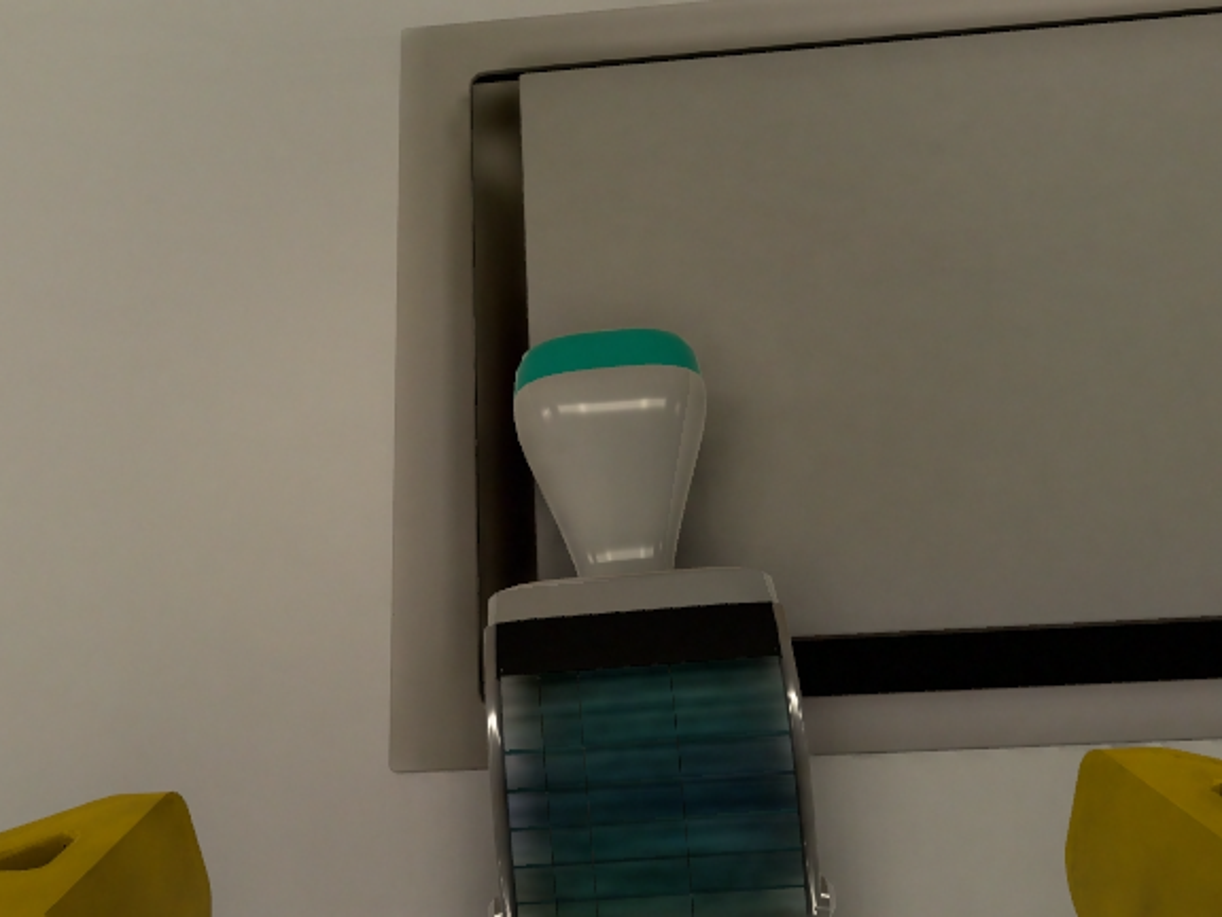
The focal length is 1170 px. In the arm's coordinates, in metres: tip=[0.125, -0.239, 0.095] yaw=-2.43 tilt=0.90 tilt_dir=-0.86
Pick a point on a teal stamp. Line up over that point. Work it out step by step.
Teal stamp: at (650, 661)
Spot straight below the gripper: (624, 870)
Gap right in the picture: about 0.005 m
Gap up in the picture: about 0.022 m
Picture right, in the arm's axes = (cos(yaw), sin(yaw)) = (cos(-2.43), sin(-2.43)) = (-0.757, -0.653)
Picture up, in the arm's axes = (-sin(yaw), cos(yaw)) = (0.653, -0.757)
Move = gap right * picture right + gap up * picture up = 0.005 * (-0.757, -0.653) + 0.022 * (0.653, -0.757) = (0.011, -0.020) m
Target = tip + move = (0.125, -0.239) + (0.011, -0.020) = (0.136, -0.259) m
Distance to move = sqrt(0.011^2 + (-0.020)^2) = 0.023 m
Already lined up (within 0.02 m)? 0.023 >= 0.02, so no
